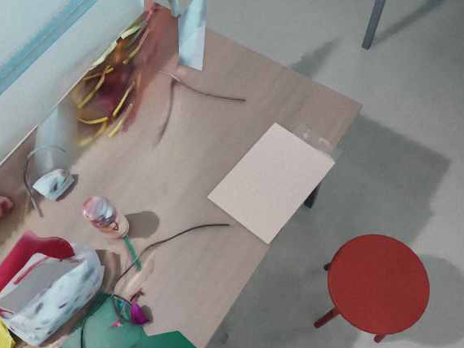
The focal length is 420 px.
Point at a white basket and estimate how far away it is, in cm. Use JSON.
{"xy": [34, 281], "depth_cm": 105.0}
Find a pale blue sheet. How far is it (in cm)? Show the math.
Pixel: (192, 37)
Opposite edges: (179, 33), (204, 35)
Size in pixels = √((204 - 179)² + (35 - 33)²) = 25 px
Physical size ≈ 8.5 cm
Depth = focal length · physical size / size in pixels = 420 · 8.5 / 25 = 142.8 cm
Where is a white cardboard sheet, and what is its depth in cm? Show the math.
Pixel: (279, 181)
Opposite edges: (237, 221), (311, 130)
Size in pixels = √((311 - 237)² + (221 - 130)²) = 117 px
Physical size ≈ 34.1 cm
Depth = focal length · physical size / size in pixels = 420 · 34.1 / 117 = 122.4 cm
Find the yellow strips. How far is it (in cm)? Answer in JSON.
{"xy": [143, 25], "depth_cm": 135.3}
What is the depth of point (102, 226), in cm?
99.2
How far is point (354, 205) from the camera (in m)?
1.904
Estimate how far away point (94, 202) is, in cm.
96.2
